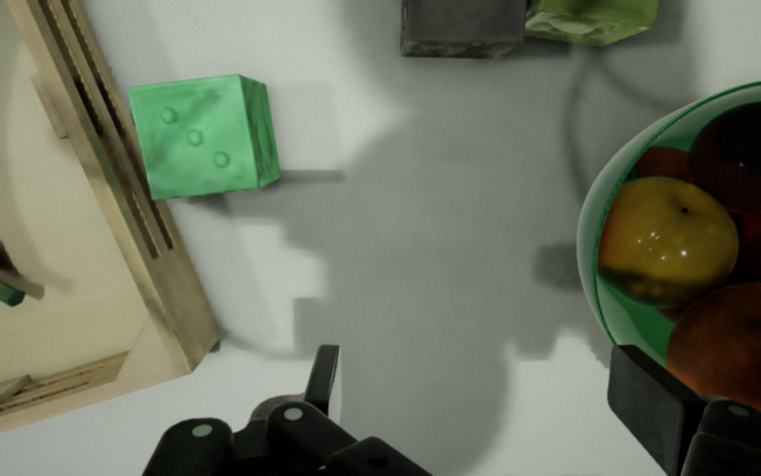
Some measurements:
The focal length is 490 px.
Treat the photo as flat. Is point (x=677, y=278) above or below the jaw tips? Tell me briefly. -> Point (x=677, y=278) appears above the jaw tips in the photo.
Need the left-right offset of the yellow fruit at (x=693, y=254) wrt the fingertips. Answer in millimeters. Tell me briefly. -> From here, 98 mm right.
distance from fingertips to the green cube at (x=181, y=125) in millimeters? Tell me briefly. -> It's 169 mm.
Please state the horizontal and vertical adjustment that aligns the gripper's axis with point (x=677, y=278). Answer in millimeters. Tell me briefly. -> Move 94 mm right and 15 mm up.
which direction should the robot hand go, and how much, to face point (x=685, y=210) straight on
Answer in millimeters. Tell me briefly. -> 103 mm right and 41 mm up should do it.
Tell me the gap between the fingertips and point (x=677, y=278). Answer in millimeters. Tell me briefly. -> Something like 103 mm.
